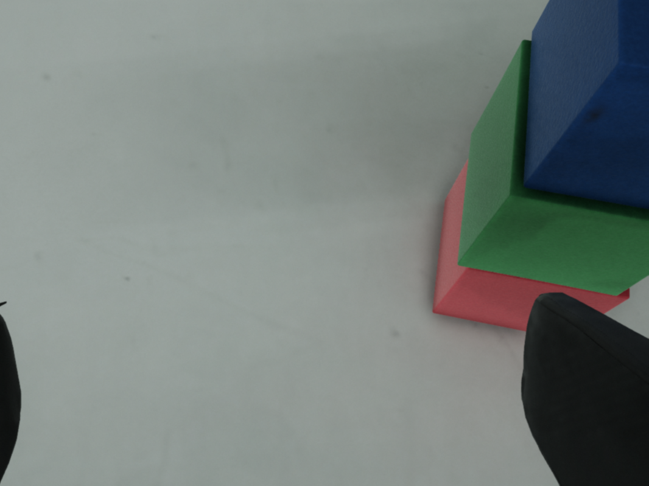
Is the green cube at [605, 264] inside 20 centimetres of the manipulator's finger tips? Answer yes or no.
yes
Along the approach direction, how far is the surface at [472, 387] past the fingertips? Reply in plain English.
For the fingertips to be even with the surface at [472, 387], the arm must advance 10.5 centimetres.
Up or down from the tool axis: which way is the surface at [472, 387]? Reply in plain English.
For pointing at the surface at [472, 387], the required vertical shift in the gripper frame is down.
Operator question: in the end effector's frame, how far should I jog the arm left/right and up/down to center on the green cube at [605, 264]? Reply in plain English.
To center the green cube at [605, 264] on the tool axis, the gripper moves 9.8 centimetres to the right and 2.3 centimetres down.
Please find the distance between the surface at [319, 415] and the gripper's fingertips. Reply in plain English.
The gap from the gripper tips to the surface at [319, 415] is around 13.9 centimetres.
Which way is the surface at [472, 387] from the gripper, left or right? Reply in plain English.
In the photo, the surface at [472, 387] is found to the right of the gripper.
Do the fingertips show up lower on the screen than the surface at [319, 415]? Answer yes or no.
No.
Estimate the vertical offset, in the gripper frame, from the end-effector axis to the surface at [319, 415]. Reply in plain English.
The up/down offset of the surface at [319, 415] from the tool axis, in gripper coordinates, is 9.6 centimetres down.
